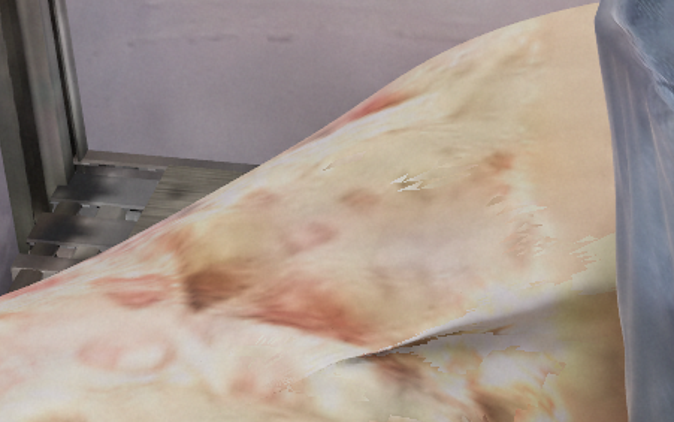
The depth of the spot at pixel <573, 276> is 1.39 meters.
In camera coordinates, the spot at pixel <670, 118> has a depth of 1.12 meters.
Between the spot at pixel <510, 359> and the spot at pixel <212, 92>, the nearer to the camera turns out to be the spot at pixel <510, 359>.
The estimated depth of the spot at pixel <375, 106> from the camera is 1.50 meters.
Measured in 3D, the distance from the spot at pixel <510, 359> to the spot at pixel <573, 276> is 0.04 meters.
